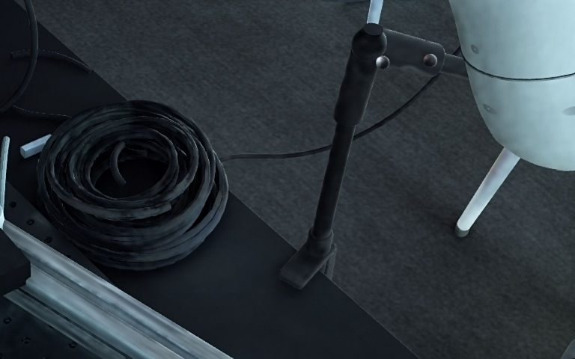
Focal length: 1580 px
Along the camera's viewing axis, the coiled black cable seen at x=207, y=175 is 4.4 ft out.
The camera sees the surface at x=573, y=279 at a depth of 8.1 ft.
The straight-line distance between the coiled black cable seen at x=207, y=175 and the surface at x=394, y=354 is 0.7 ft.
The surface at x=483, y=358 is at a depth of 7.7 ft.
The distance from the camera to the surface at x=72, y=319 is 3.9 ft.
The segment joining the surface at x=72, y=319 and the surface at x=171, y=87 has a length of 5.1 ft.
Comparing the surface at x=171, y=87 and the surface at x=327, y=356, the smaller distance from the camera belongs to the surface at x=327, y=356.
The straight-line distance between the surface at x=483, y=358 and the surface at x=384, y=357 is 3.7 ft.
